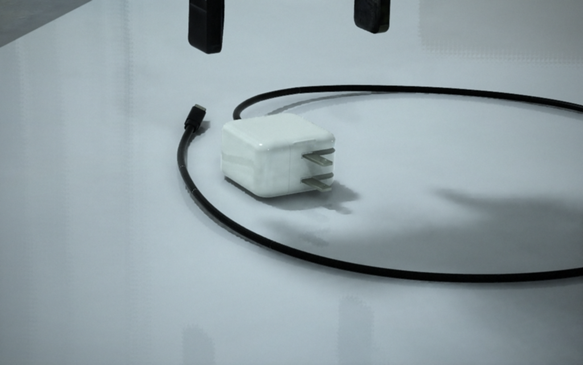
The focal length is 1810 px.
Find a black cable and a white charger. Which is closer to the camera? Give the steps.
Black cable: pixel (198, 113), depth ≈ 97.3 cm
White charger: pixel (299, 161), depth ≈ 87.2 cm
Compare the depths: 87.2 < 97.3
Answer: white charger
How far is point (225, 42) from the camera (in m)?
1.13
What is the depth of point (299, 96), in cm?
103.3
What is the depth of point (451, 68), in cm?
109.9
